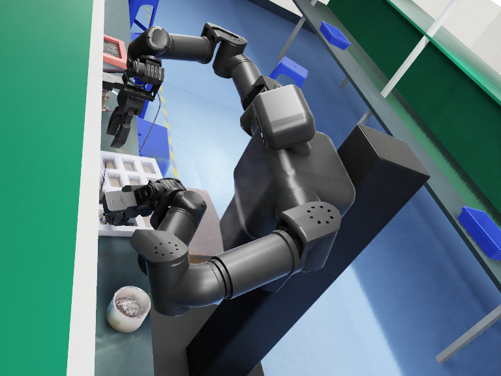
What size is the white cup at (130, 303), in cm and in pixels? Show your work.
Actual size ≈ 10.6 cm
Endpoints: (118, 330), (139, 287)
Size in pixels = √((139 − 118)² + (330 − 287)²) = 48 px
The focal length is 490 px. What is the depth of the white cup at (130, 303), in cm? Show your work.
Depth = focal length × actual size / size in pixels = 490 × 10.6 / 48 = 108.2 cm
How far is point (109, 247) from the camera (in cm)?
133.5
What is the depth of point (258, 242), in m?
0.94
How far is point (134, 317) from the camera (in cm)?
112.8
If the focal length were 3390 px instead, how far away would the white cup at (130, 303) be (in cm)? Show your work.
Depth = focal length × actual size / size in pixels = 3390 × 10.6 / 48 = 748.6 cm
